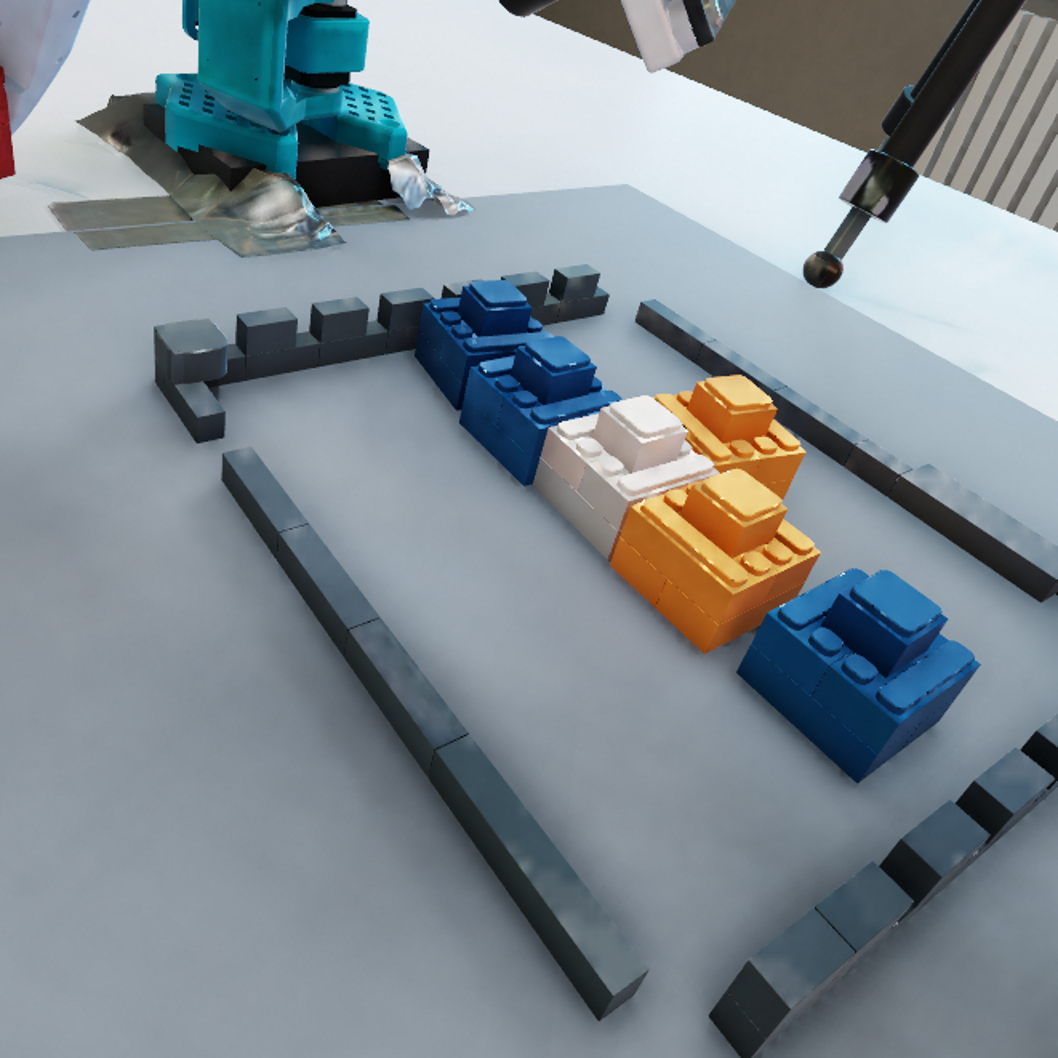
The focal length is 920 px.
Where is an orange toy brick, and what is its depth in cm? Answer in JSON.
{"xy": [727, 565], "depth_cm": 19.9}
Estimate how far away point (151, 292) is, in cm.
30.2
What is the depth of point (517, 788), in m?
0.171
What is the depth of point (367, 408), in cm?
26.6
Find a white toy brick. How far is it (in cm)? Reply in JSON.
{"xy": [605, 445], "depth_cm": 23.1}
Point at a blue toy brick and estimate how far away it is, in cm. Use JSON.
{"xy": [853, 636], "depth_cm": 18.5}
